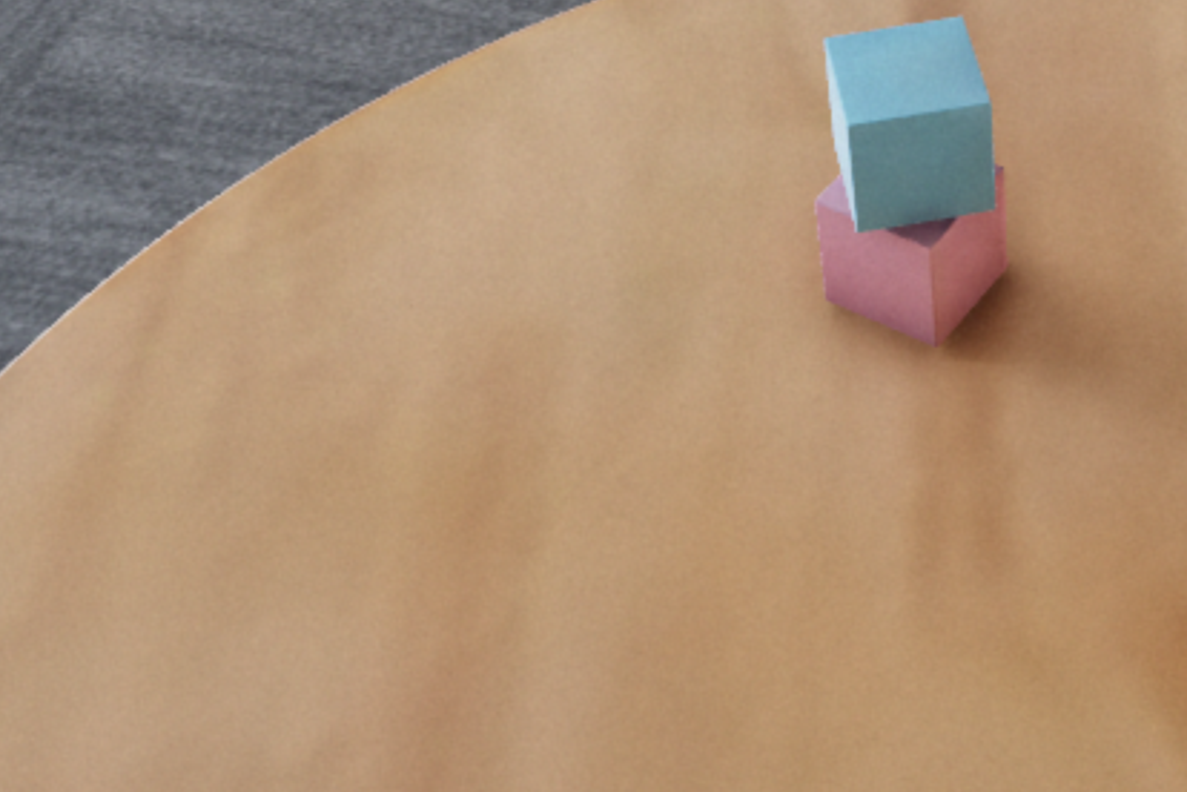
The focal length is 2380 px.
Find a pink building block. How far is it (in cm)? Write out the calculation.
Pixel: (861, 274)
Edges: (820, 263), (1006, 253)
Span in pixels = sqrt((1006 - 820)^2 + (263 - 253)^2) = 186 px
Actual span ≈ 4.2 cm
Distance = focal length * actual span / span in pixels = 2380 * 4.2 / 186 = 53.7 cm
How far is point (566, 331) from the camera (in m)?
0.527
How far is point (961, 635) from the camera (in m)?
0.458
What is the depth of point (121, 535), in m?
0.489
